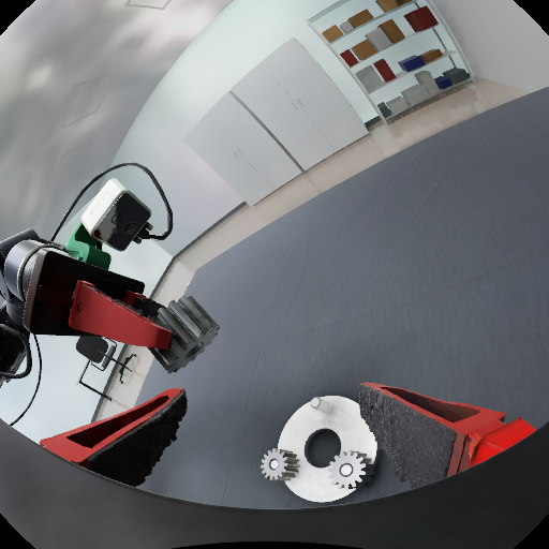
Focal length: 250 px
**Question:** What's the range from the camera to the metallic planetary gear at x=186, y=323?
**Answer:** 12.5 centimetres

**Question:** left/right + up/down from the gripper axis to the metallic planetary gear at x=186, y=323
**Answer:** left: 4.6 centimetres / up: 2.3 centimetres

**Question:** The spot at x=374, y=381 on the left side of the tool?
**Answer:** nope

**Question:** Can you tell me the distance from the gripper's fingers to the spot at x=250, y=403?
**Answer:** 33.7 centimetres

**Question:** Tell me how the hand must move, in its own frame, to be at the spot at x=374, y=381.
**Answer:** right: 12.1 centimetres / down: 6.6 centimetres / forward: 18.7 centimetres

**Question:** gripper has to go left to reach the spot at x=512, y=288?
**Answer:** nope

